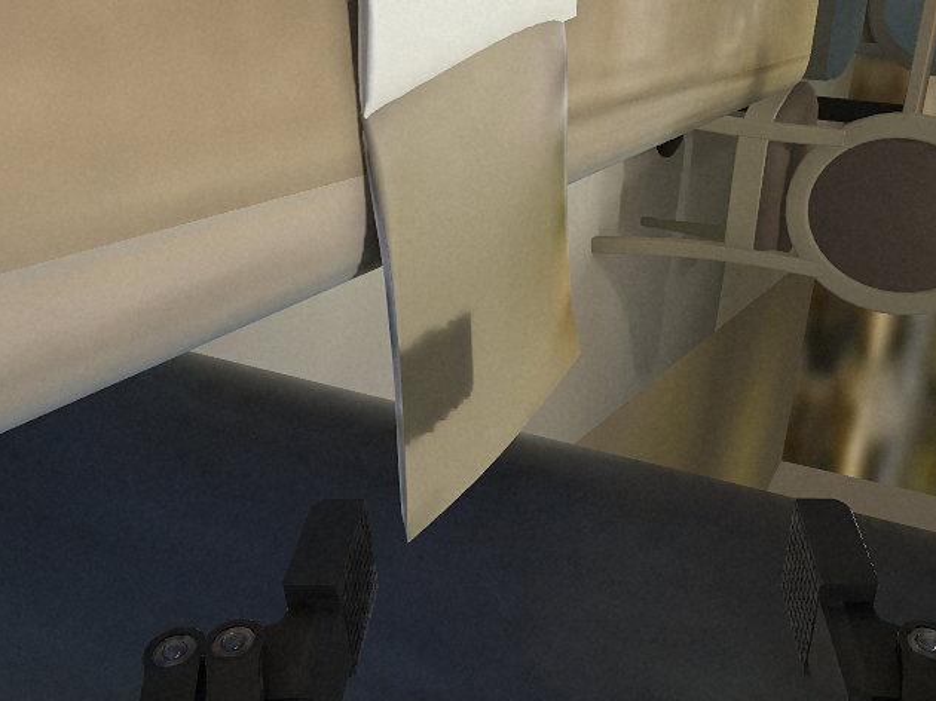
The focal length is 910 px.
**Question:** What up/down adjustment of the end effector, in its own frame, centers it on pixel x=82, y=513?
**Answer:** 8.1cm down

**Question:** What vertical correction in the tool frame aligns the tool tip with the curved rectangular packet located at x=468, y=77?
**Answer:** 5.8cm up

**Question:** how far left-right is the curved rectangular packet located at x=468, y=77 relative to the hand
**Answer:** 1.9cm left

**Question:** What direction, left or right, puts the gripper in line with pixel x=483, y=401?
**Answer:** Left

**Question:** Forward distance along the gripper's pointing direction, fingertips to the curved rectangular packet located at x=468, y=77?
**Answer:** 5.3cm

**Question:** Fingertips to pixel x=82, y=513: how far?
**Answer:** 19.7cm

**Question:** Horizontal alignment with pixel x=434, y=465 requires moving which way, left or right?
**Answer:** Left

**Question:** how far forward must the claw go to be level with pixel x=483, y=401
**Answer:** 5.5cm

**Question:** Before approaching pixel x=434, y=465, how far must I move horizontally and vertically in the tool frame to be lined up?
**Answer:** 2.8cm left, 1.2cm down

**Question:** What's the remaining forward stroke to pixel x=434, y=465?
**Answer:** 3.8cm

